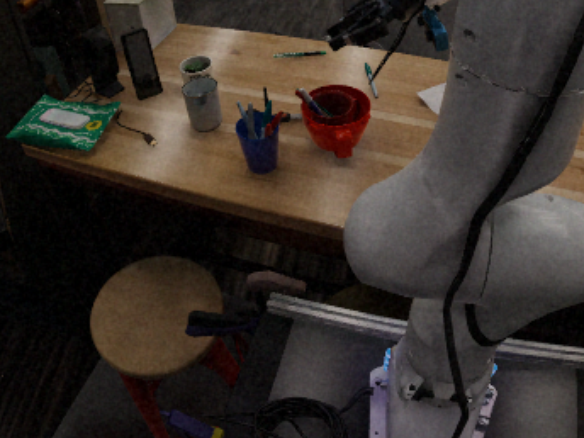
How much distance separates the camera from the point at <376, 303>? Report lengths in mm. Spell it out.
Answer: one thousand one hundred thirty millimetres
How much distance separates the camera from the stool located at <128, 333>? Report lengths in mm. Spell it out.
Answer: one thousand one hundred thirty-five millimetres
How much distance separates the camera from the speaker located at <134, 51>? Report lengths in mm. Spell it out.
Answer: one thousand ninety-seven millimetres
